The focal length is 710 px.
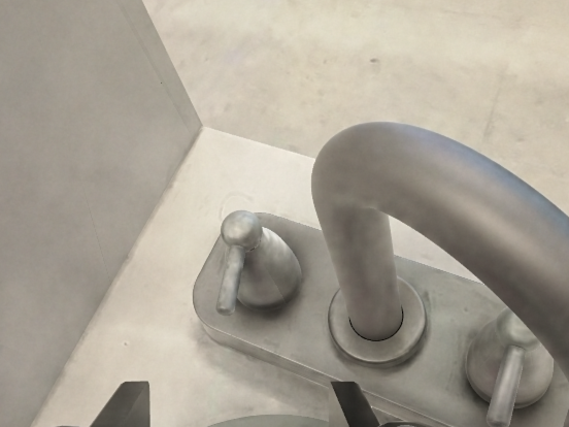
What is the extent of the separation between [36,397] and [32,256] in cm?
7.0

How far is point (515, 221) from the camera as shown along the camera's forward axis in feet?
0.415

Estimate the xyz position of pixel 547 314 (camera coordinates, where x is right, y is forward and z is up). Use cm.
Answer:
(4.6, 12.7, -1.8)

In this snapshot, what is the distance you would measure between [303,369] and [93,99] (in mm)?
134

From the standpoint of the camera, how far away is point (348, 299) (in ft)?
0.787

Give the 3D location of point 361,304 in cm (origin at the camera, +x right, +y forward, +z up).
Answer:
(2.6, 23.8, -3.1)

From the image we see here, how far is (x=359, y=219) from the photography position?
183 millimetres

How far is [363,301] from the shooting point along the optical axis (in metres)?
0.235

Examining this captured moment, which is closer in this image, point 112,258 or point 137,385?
point 137,385

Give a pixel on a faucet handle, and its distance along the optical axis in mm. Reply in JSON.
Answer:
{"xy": [274, 270], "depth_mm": 269}

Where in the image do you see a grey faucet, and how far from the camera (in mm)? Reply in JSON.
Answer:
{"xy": [387, 170], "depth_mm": 141}

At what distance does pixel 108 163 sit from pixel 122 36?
5.3 cm

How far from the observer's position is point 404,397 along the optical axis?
0.263m

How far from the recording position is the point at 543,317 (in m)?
0.128

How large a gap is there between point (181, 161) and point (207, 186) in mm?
21

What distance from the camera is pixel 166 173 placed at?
0.342 metres

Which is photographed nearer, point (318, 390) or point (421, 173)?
point (421, 173)

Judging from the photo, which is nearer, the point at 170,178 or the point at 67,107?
the point at 67,107

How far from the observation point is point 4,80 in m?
0.230
